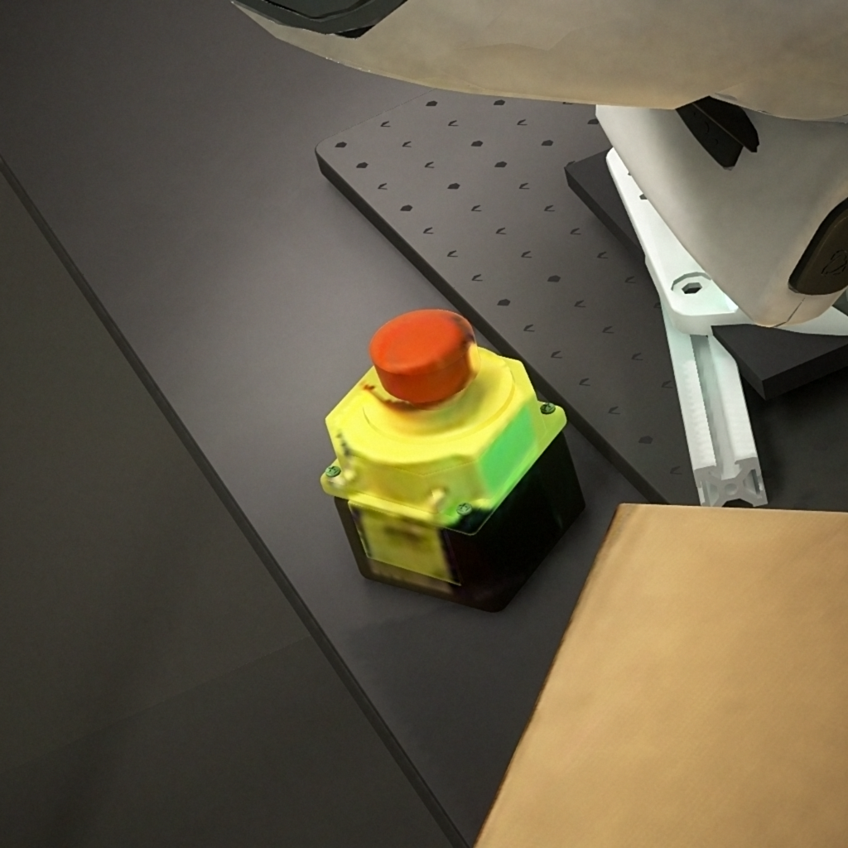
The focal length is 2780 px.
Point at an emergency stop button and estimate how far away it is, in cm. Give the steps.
Location: (471, 424)
Endpoints: (360, 572), (523, 366)
Apparent size = √((523 − 360)² + (572 − 366)²) = 263 px
Actual size ≈ 10.8 cm
Depth = focal length × actual size ÷ apparent size = 2780 × 10.8 ÷ 263 = 114.2 cm
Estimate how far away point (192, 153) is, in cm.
144.4
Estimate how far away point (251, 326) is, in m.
1.297
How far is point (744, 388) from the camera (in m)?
1.140
